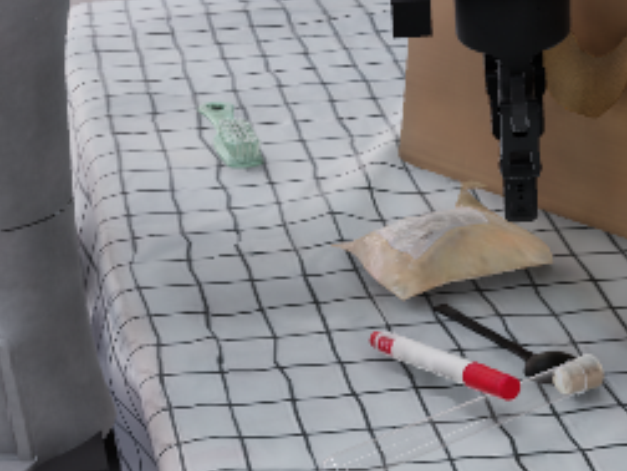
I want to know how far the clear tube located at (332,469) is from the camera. Its depth is about 1.18 m.
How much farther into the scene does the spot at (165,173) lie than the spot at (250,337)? Approximately 0.29 m.
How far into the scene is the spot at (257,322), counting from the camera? It's 1.41 m away.
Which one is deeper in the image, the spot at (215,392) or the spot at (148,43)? The spot at (148,43) is further.
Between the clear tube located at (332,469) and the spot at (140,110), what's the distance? Best guess: 0.71 m.
